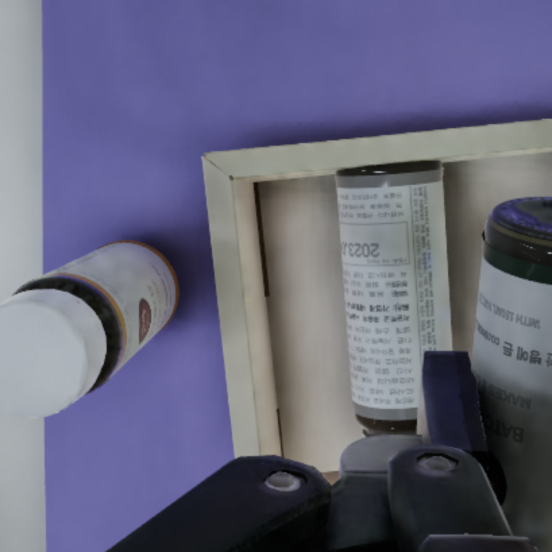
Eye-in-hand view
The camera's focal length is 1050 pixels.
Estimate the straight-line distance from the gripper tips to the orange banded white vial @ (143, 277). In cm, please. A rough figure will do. About 10 centimetres
